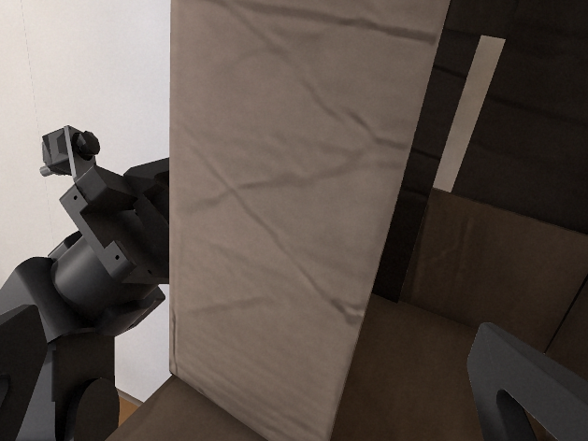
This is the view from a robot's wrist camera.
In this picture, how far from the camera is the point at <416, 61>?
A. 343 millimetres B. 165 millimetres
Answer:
B.
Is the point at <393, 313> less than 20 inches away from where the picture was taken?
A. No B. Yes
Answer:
B.
